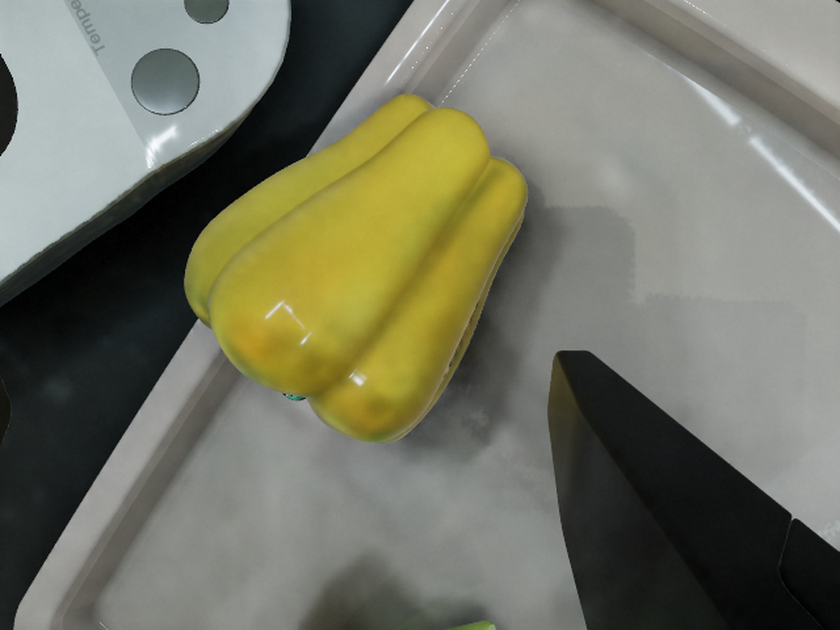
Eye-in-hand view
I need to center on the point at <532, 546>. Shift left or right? Right
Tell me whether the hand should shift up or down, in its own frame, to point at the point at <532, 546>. Down
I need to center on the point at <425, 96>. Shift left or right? Right
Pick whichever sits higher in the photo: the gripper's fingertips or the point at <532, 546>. The gripper's fingertips
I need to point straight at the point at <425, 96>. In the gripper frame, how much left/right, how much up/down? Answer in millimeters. Right 19 millimeters, then up 15 millimeters
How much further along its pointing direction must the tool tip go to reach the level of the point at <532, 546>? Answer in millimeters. 34 millimeters
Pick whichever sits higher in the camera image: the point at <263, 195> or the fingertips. The point at <263, 195>
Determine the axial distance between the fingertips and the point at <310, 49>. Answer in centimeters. 9.3 centimeters
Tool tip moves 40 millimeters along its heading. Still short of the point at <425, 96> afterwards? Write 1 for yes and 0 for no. 1
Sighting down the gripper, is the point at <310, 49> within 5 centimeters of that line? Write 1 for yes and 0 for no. 1
